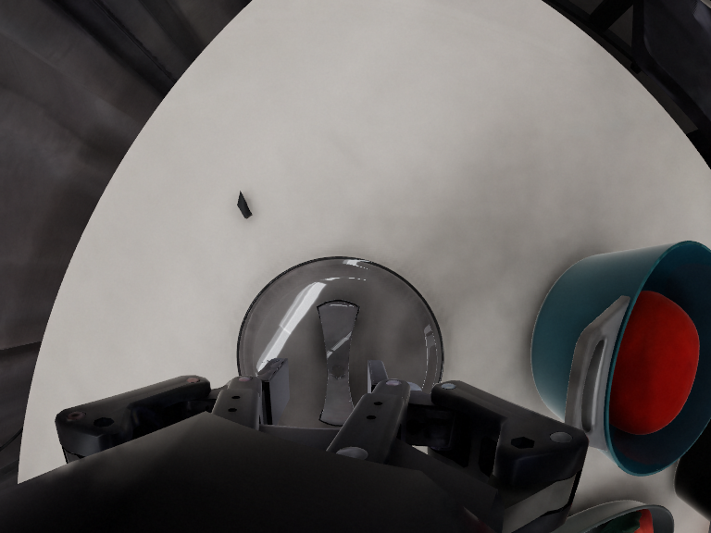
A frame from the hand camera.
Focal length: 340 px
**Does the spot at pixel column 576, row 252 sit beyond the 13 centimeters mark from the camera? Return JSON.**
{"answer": true}

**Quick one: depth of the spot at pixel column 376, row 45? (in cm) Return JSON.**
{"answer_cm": 18.3}

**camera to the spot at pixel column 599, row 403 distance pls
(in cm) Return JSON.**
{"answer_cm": 10.0}

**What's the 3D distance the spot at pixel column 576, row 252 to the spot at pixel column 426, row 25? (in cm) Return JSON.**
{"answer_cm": 17.5}

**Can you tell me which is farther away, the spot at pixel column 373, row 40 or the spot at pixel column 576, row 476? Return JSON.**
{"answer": "spot at pixel column 373, row 40"}

